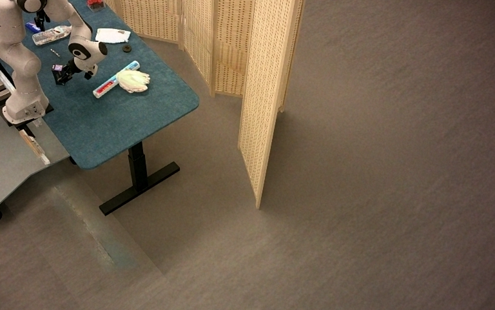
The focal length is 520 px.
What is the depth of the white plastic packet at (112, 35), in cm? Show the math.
True size ≈ 18.1 cm
Edges: (96, 34), (128, 37)
Apparent size = sqrt((128 - 96)^2 + (37 - 34)^2) = 32 px
Depth = focal length * true size / apparent size = 520 * 18.1 / 32 = 294.1 cm
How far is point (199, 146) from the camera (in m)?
3.548
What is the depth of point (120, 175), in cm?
335.9
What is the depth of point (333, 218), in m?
3.304
